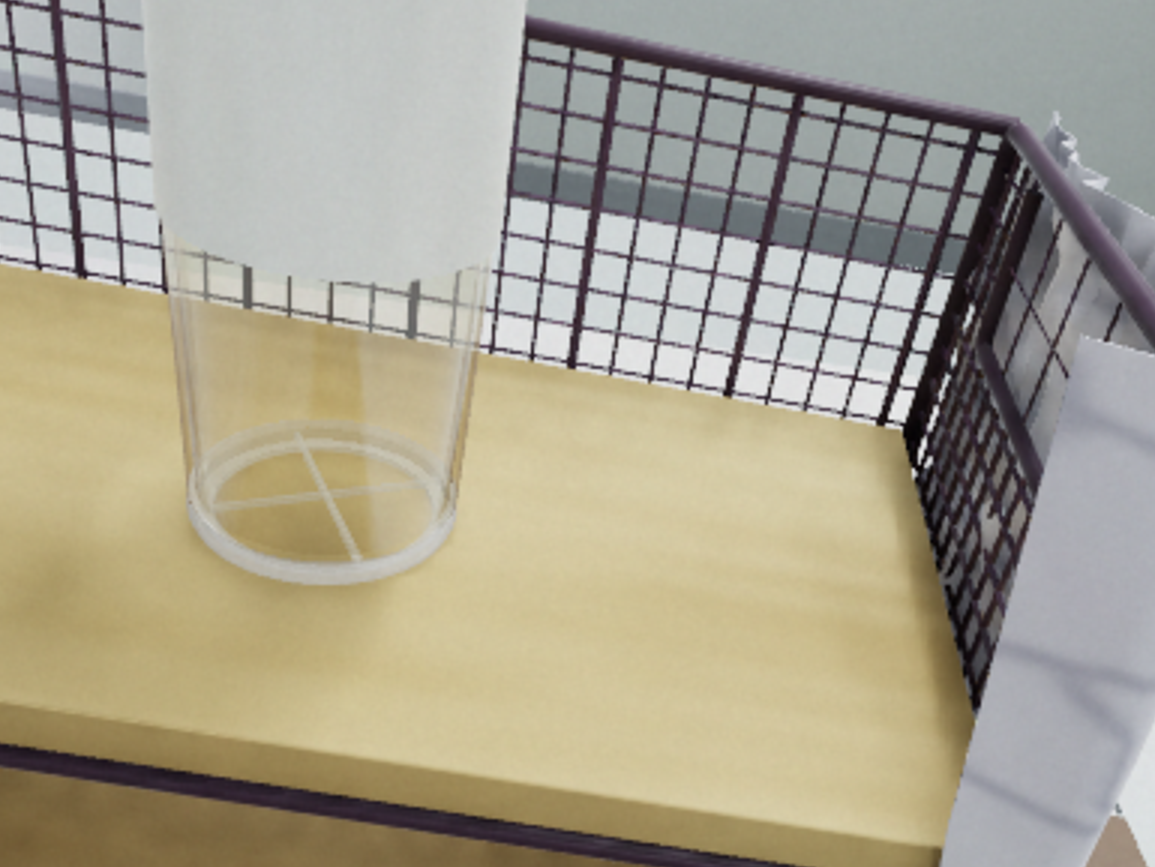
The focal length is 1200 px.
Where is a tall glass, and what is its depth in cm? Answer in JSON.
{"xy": [337, 433], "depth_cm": 22.1}
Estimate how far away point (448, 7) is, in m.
0.185
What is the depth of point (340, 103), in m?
0.186
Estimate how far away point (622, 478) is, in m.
0.297
